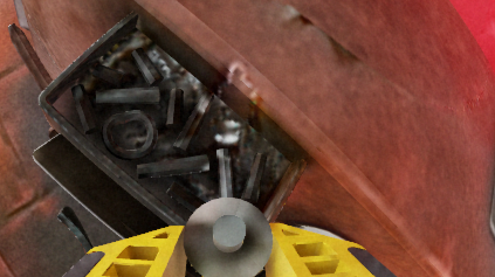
**Question:** What's the z-distance of the dark metal ring from the camera? No need to be exact.
**Answer:** about 6 in

**Question:** Does the short grey bar at column 132, row 96 appear on the left or right relative to the tool tip?
**Answer:** left

**Question:** Please estimate how far the short grey bar at column 132, row 96 lies ahead of the gripper tips along its pointing axis. No need to be exact.
**Answer:** about 3 in

